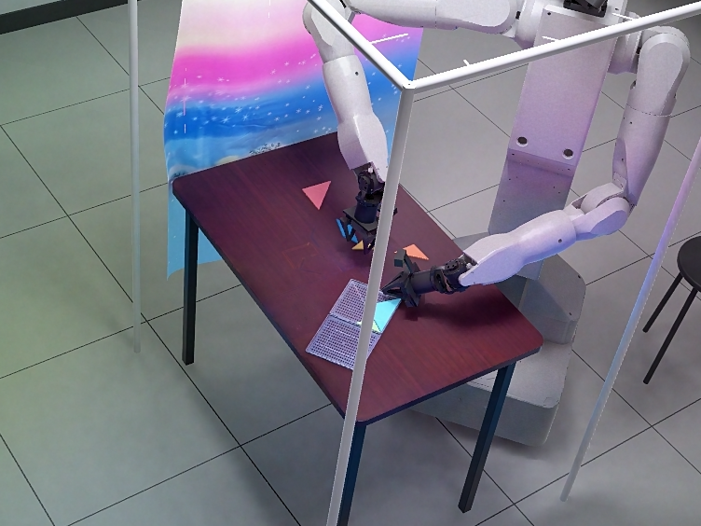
What's the depth of the large pink triangle at pixel x=317, y=189 in this frame? Answer in feet.
Answer:
approx. 11.2 feet
Please tell me the depth of pixel x=532, y=35 as seen from the camera. Answer in feet.
Answer:
approx. 9.5 feet
What's the depth of pixel x=365, y=339 in this frame? Answer in feet.
Answer:
approx. 8.0 feet
depth from camera for the perforated tray at pixel x=342, y=318
Answer in feet.
Answer:
approx. 10.0 feet
For this image, determine the depth of the large light blue triangle at pixel x=382, y=311. Answer in feet.
Answer:
approx. 10.1 feet
